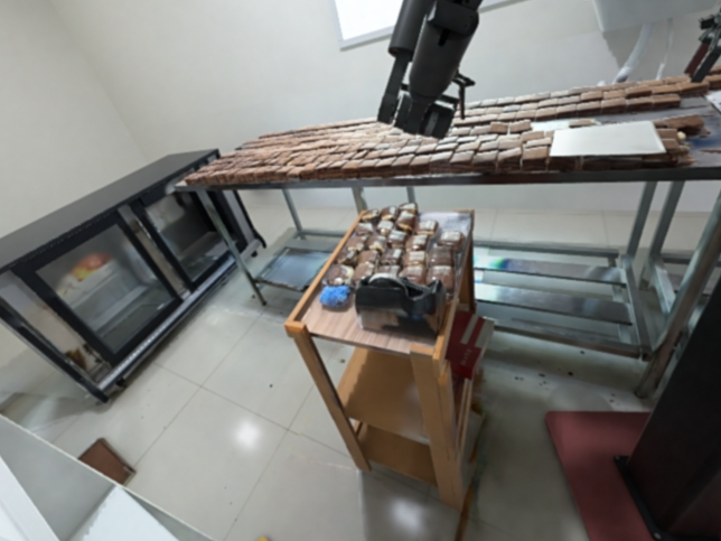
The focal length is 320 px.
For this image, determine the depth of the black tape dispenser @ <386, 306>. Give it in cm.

64.7 cm.

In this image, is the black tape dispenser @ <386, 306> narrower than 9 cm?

No.

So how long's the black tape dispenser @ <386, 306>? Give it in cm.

18.4 cm.

